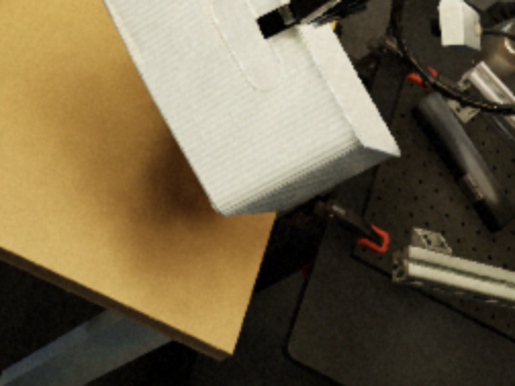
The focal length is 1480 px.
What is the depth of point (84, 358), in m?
2.086
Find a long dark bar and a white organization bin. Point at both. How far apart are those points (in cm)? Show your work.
Long dark bar: pixel (497, 213), depth ≈ 194.2 cm
White organization bin: pixel (193, 37), depth ≈ 144.0 cm
Difference in the image plane ≈ 43.1 cm
Depth difference = 194.2 - 144.0 = 50.2 cm
Total distance = √(difference in the image plane² + depth difference²) = √(43.1² + 50.2²) = 66.2 cm
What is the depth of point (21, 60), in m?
1.747
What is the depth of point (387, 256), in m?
1.872
